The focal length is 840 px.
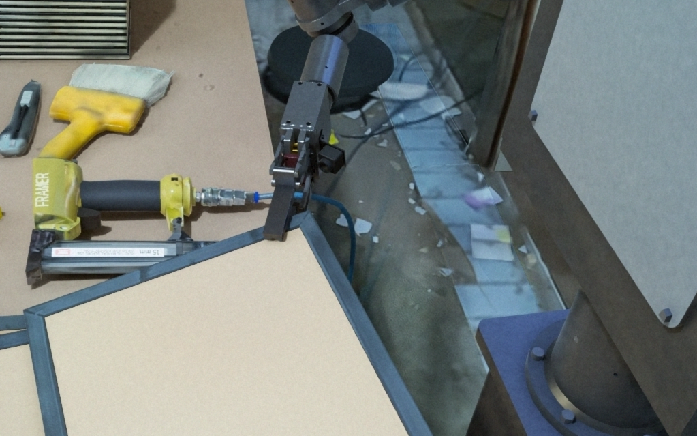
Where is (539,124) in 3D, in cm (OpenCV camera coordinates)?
(13.3, -6.5, 58.7)

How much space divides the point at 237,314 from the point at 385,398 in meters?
0.174

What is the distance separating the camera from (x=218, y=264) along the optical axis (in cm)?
86.7

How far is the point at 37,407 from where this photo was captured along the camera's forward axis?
0.777m

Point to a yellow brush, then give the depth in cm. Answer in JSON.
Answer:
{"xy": [90, 108], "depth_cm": 116.2}

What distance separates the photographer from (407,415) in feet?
2.390

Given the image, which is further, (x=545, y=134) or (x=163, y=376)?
(x=163, y=376)

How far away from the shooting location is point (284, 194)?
90.3 centimetres

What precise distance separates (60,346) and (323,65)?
455 millimetres

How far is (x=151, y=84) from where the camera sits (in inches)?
48.65

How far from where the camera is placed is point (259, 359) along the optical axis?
78.2 cm

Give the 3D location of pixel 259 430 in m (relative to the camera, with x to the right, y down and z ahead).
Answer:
(-0.078, 0.184, 0.731)

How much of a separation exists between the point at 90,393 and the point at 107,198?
0.984ft

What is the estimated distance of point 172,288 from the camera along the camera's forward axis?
850 mm

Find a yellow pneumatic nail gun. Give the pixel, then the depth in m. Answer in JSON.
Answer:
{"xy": [49, 245], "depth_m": 0.945}

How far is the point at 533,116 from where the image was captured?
0.588 m

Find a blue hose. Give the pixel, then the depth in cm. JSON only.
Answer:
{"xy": [352, 233], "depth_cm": 115.0}

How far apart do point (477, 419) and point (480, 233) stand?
173.9cm

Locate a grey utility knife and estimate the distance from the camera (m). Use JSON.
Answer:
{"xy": [31, 93], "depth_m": 1.181}

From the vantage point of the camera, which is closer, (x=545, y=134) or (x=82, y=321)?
(x=545, y=134)

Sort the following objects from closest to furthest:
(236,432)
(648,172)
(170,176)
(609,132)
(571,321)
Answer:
(648,172)
(609,132)
(571,321)
(236,432)
(170,176)
